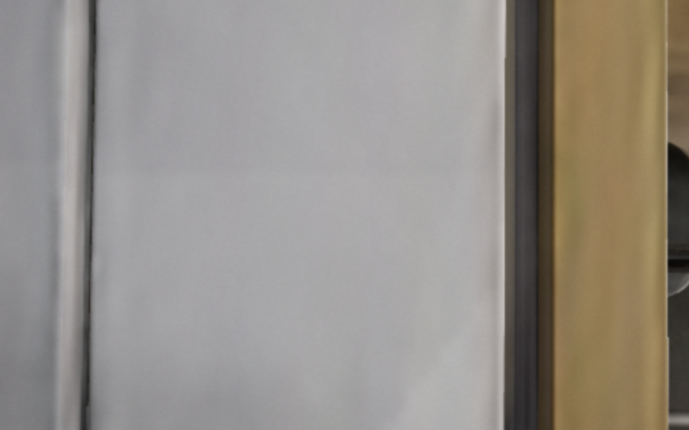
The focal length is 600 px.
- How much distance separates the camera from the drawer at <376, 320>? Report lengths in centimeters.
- Around 19.8 cm.
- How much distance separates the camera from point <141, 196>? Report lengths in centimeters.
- Around 20.6 cm.
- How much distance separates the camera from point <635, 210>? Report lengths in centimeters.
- Around 18.8 cm.
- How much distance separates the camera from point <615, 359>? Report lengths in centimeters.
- Around 18.6 cm.
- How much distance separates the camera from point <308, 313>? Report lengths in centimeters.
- Around 20.0 cm.
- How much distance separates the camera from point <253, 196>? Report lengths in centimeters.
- Around 20.4 cm.
